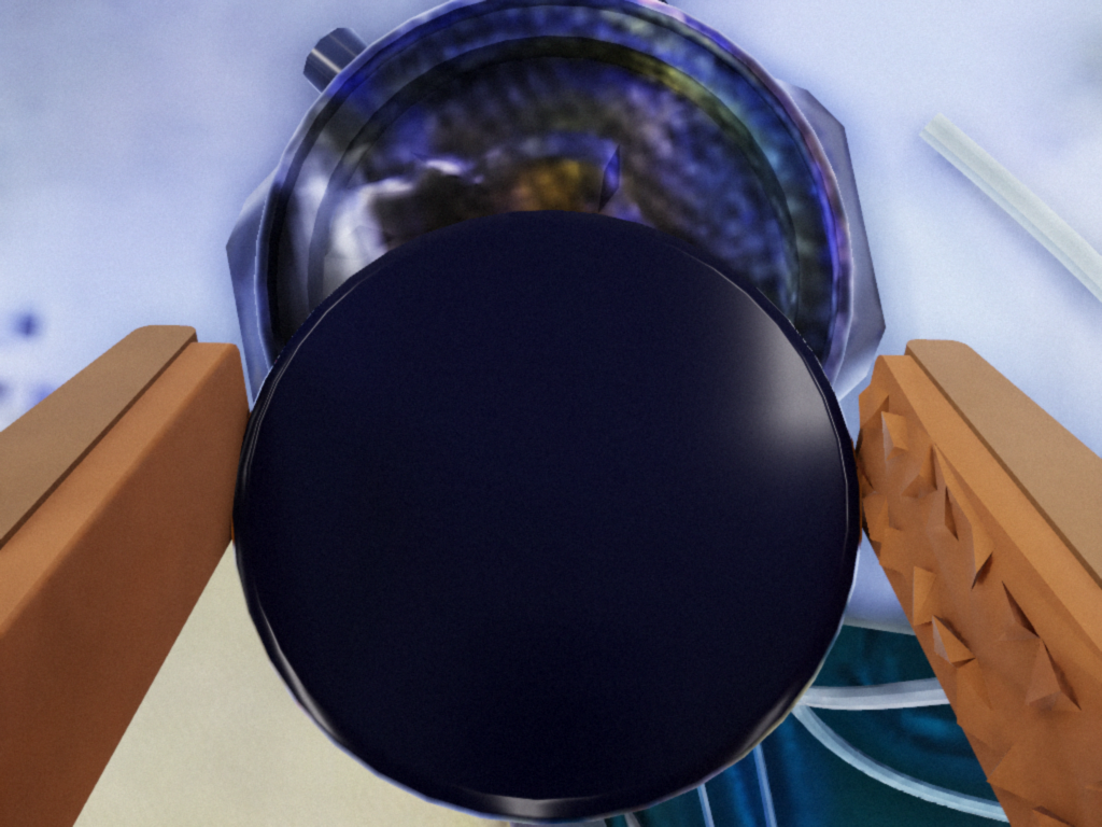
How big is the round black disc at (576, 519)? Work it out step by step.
True size ≈ 4.3 cm
Edge pixels: (235, 480), (859, 553)
Apparent size = √((859 - 235)² + (553 - 480)²) = 628 px
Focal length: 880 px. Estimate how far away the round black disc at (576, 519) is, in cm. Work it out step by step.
Depth = focal length · true size / apparent size = 880 · 4.3 / 628 = 6.0 cm
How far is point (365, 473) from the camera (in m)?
0.062
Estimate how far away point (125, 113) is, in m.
0.085
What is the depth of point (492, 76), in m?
0.076
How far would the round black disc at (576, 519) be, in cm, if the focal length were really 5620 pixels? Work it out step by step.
Depth = focal length · true size / apparent size = 5620 · 4.3 / 628 = 38.5 cm
